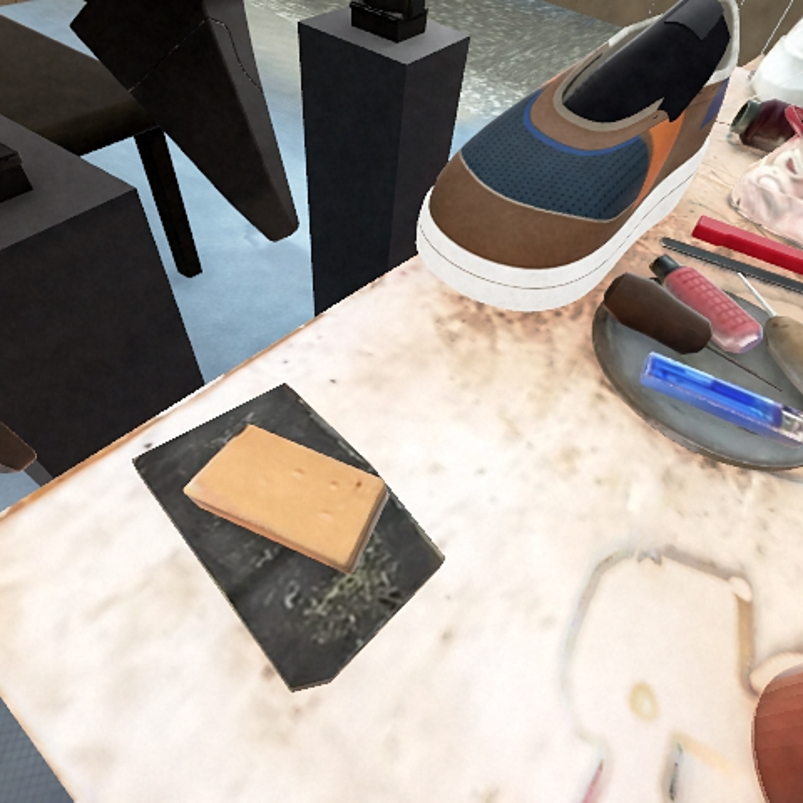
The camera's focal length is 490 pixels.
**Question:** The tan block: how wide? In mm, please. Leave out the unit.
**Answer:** 35

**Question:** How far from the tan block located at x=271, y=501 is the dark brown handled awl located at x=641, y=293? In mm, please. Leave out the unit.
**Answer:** 207

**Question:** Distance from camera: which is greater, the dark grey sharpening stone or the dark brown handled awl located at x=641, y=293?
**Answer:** dark brown handled awl

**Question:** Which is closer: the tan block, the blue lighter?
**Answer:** tan block

